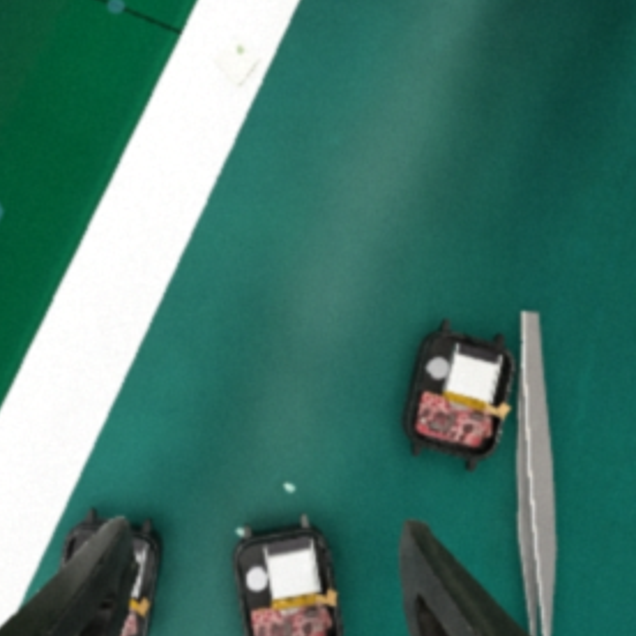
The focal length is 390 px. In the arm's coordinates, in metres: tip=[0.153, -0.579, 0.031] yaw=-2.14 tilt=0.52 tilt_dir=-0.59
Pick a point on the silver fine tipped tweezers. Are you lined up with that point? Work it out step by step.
Silver fine tipped tweezers: pixel (542, 528)
Where the gripper would land: (267, 466)
Error right in the image ≈ 0.102 m
Error up in the image ≈ -0.020 m
Image right, in the arm's axes = (cos(yaw), sin(yaw)) = (cos(-2.14), sin(-2.14)) = (-0.539, -0.842)
Image up, in the arm's axes = (-sin(yaw), cos(yaw)) = (0.842, -0.539)
Move = error right × image right + error up × image up = 0.102 × (-0.539, -0.842) + (-0.020) × (0.842, -0.539) = (-0.072, -0.075) m
Target = tip + move = (0.153, -0.579) + (-0.072, -0.075) = (0.081, -0.654) m
Distance to move = √((-0.072)² + (-0.075)²) = 0.104 m
Lined up (within 0.02 m)? 0.104 ≥ 0.02, so no
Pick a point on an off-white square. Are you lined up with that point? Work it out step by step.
Off-white square: pixel (240, 58)
Where the gripper would land: (267, 466)
Error right in the image ≈ -0.013 m
Error up in the image ≈ 0.172 m
Image right, in the arm's axes = (cos(yaw), sin(yaw)) = (cos(-2.14), sin(-2.14)) = (-0.539, -0.842)
Image up, in the arm's axes = (-sin(yaw), cos(yaw)) = (0.842, -0.539)
Move = error right × image right + error up × image up = -0.013 × (-0.539, -0.842) + 0.172 × (0.842, -0.539) = (0.152, -0.082) m
Target = tip + move = (0.153, -0.579) + (0.152, -0.082) = (0.305, -0.661) m
Distance to move = √(0.152² + (-0.082)²) = 0.173 m
Lined up (within 0.02 m)? 0.173 ≥ 0.02, so no
